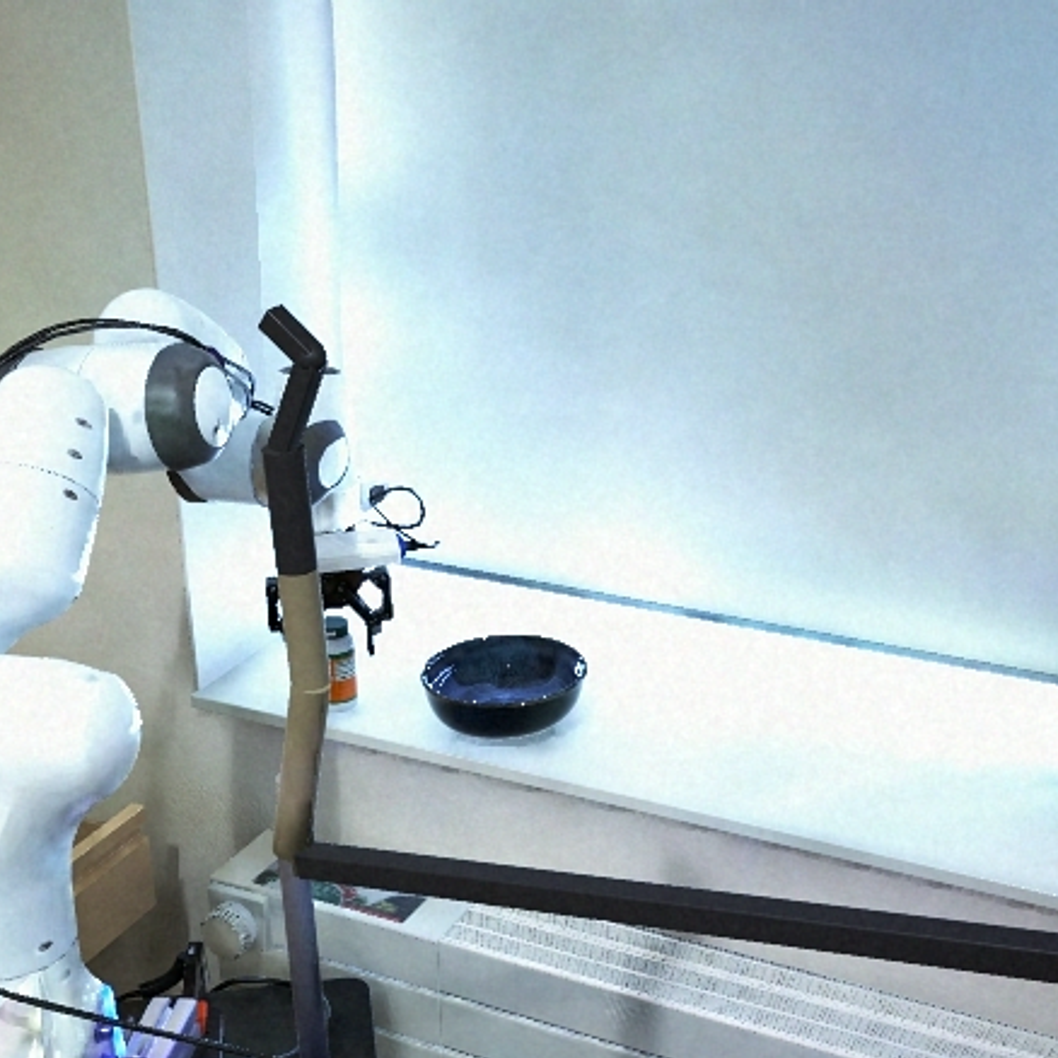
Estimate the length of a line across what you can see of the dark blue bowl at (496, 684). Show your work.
True size ≈ 17.7 cm
Edges: (423, 686), (582, 686)
Size in the image = 582 − 423 = 159 px
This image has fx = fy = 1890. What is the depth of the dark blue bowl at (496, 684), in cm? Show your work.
Depth = focal length × true size / size in the image = 1890 × 17.7 / 159 = 210.4 cm
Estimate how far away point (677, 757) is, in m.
2.069
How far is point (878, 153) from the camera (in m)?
1.996
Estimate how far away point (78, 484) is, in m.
1.463
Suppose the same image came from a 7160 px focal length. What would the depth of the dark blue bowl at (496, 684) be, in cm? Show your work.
Depth = focal length × true size / size in the image = 7160 × 17.7 / 159 = 797.1 cm
